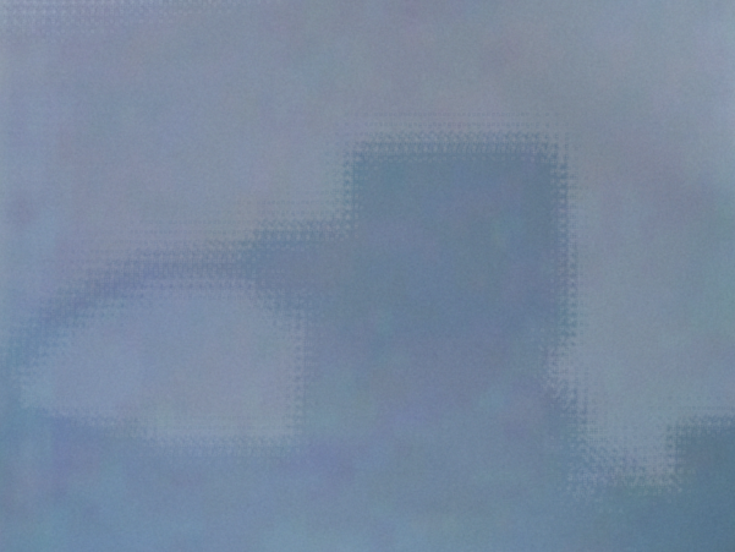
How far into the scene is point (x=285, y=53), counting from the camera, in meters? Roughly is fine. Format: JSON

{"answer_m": 0.07}

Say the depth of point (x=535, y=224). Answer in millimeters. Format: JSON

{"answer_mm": 71}

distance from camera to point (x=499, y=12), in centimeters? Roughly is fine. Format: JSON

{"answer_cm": 7}

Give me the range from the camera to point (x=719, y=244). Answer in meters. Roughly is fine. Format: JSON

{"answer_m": 0.07}

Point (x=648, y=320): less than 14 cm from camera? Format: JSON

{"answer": true}

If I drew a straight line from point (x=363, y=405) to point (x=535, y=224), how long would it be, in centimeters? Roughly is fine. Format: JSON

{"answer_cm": 2}

